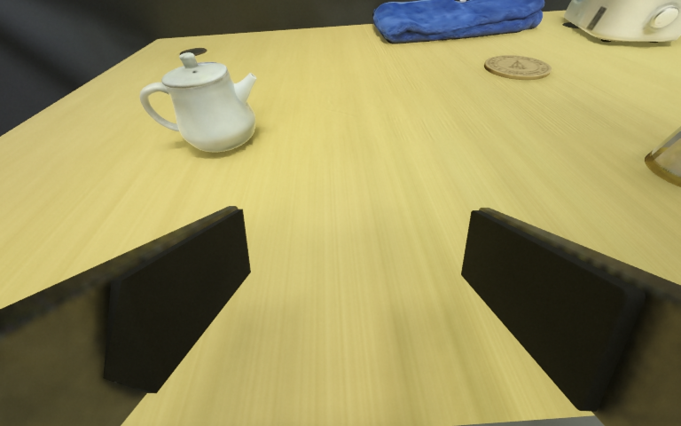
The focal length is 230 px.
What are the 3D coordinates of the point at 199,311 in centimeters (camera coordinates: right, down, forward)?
(-3.9, 2.8, 6.4)

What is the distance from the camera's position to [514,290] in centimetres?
6.4

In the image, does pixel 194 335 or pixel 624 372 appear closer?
pixel 624 372

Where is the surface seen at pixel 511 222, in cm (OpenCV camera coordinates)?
(5.3, 0.3, 7.1)

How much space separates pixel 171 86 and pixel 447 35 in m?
0.55

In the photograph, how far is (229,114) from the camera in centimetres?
24.2

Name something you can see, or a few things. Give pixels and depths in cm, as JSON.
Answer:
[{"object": "white teapot lid", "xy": [209, 73], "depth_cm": 22.4}, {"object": "round coaster", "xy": [522, 72], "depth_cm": 36.4}]

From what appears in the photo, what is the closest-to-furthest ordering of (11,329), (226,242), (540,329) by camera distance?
(11,329) < (540,329) < (226,242)

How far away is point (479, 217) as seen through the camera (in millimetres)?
82

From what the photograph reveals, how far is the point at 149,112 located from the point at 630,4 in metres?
0.77

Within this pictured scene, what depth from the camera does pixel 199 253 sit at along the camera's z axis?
0.211 feet

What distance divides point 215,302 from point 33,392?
1.59 inches

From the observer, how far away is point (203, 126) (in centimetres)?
23.7

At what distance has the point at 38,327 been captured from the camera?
3.3cm

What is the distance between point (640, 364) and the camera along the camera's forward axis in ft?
0.13

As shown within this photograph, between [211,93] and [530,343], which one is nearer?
[530,343]

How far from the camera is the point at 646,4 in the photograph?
0.39 meters

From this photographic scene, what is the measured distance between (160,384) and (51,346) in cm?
2.5
